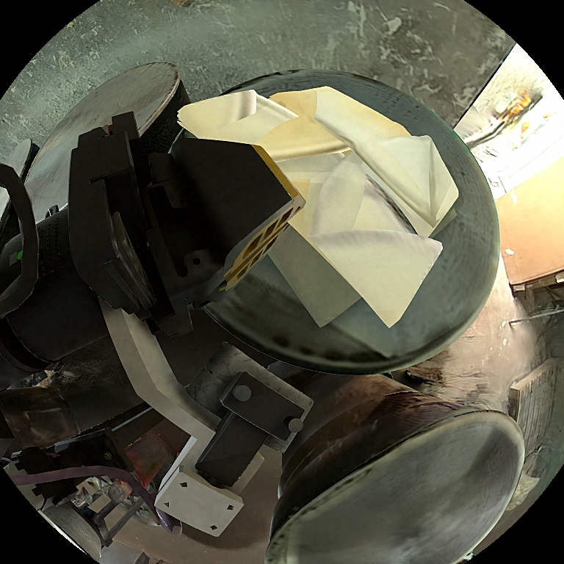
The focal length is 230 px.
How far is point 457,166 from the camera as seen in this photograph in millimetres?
199

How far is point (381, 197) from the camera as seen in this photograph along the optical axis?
0.478 ft

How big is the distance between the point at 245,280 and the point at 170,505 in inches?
5.83

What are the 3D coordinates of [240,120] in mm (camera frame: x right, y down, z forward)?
(-28, -109, 127)

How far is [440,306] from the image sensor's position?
165mm

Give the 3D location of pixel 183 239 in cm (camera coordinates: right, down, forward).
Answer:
(-3.5, -1.5, 7.6)

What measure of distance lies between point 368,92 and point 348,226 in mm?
259

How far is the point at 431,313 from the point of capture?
0.164m

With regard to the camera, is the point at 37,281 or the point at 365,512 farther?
the point at 365,512

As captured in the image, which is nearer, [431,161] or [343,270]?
[343,270]

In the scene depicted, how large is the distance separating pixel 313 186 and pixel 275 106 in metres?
0.081

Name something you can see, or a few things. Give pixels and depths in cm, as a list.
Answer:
- thin cream sheet (368, 205): 13.8 cm

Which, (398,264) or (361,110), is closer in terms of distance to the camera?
(398,264)

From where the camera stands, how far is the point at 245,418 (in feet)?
0.177

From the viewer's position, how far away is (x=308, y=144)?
5.30 inches

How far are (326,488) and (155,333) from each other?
20.2cm

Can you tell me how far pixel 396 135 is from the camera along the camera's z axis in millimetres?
162

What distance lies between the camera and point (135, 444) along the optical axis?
2.667 feet
